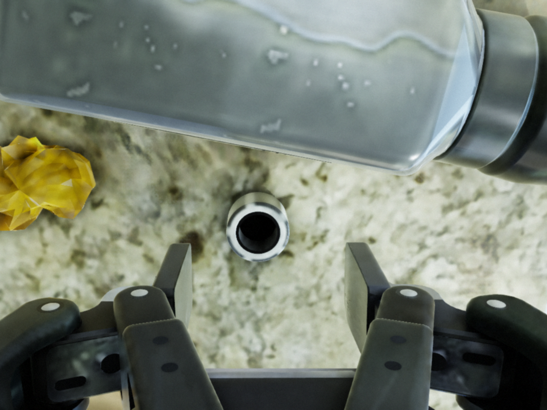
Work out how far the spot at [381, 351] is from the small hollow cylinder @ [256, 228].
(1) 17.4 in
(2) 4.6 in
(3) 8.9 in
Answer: (2) 4.6 in
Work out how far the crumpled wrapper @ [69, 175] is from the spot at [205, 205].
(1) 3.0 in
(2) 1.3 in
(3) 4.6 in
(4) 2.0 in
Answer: (4) 2.0 in
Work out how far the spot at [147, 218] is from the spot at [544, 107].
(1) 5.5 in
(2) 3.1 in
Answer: (1) 5.5 in
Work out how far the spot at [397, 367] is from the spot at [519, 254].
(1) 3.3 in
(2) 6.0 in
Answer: (2) 6.0 in
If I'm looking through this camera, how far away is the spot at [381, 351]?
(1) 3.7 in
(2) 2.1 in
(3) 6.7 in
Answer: (1) 3.7 in
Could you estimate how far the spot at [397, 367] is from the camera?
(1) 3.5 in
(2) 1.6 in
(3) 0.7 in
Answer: (1) 3.5 in
